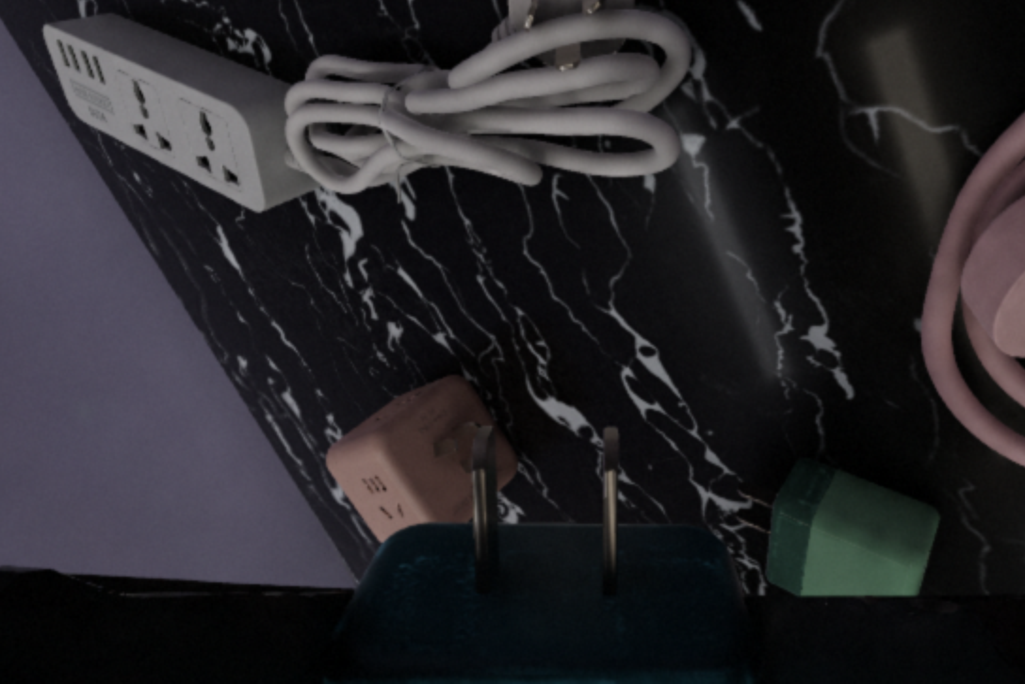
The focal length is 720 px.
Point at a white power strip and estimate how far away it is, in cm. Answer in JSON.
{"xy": [238, 125], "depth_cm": 28.9}
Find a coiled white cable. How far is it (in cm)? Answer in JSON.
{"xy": [568, 16], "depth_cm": 17.7}
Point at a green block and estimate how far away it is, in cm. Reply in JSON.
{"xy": [892, 553], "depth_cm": 20.8}
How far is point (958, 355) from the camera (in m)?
0.197
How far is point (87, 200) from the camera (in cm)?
53.4
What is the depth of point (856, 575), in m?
0.219
